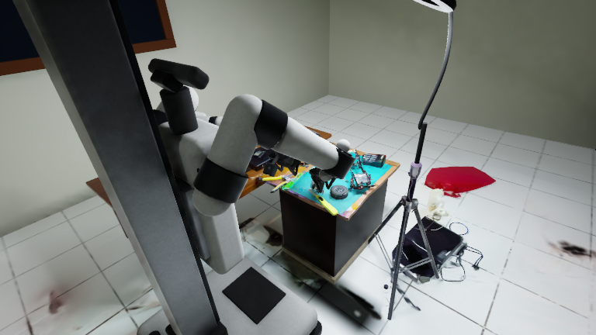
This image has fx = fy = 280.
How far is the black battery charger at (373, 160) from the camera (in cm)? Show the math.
True size ≈ 11.2 cm
Edge pixels: (361, 159), (385, 161)
Apparent size = √((385 - 361)² + (161 - 159)²) = 24 px
Distance = focal length × true size / apparent size = 280 × 11.2 / 24 = 130.7 cm
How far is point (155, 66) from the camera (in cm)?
60.3
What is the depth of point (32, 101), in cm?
158.8
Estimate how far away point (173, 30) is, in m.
2.033
